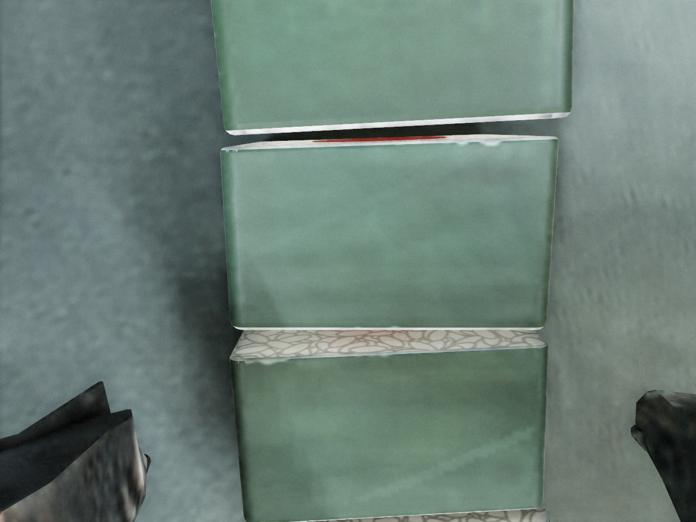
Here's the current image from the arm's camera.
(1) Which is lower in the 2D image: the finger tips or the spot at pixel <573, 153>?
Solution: the finger tips
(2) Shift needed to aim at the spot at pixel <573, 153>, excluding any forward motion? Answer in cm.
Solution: right: 3.2cm, up: 2.8cm
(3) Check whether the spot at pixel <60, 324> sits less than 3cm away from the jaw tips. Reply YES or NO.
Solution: NO
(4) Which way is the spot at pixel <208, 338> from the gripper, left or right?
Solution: left
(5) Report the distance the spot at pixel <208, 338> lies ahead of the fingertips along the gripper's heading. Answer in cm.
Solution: 2.6cm
